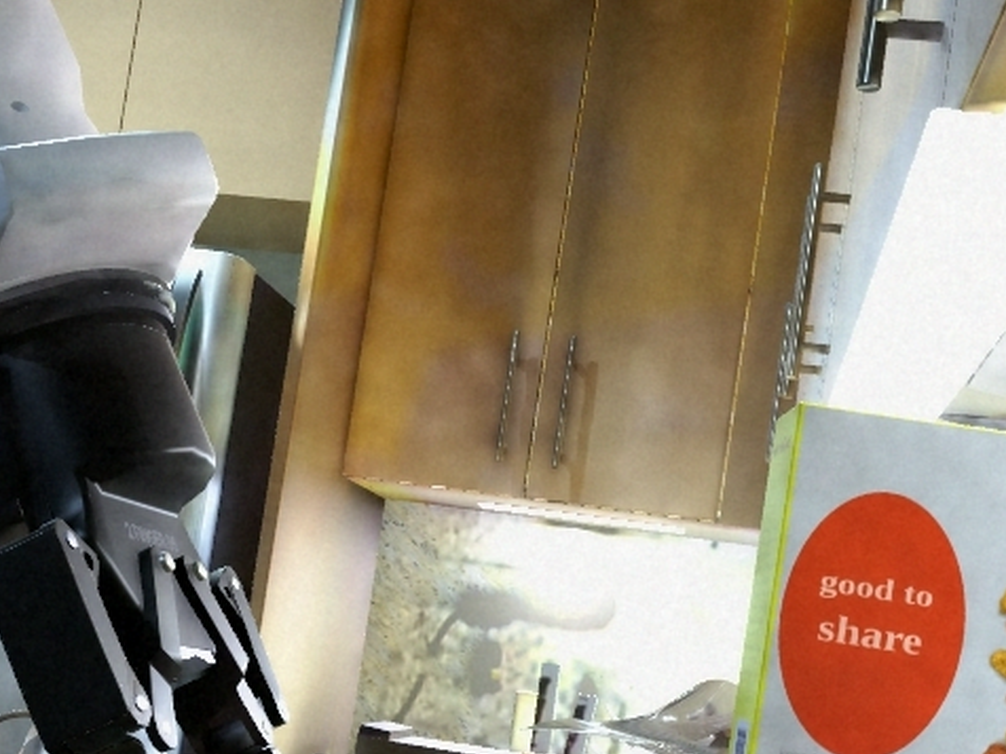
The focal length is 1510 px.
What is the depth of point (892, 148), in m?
0.939
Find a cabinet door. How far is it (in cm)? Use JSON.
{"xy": [662, 357], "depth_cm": 230.1}
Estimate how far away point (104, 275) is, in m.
0.440
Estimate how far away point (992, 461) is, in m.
0.564
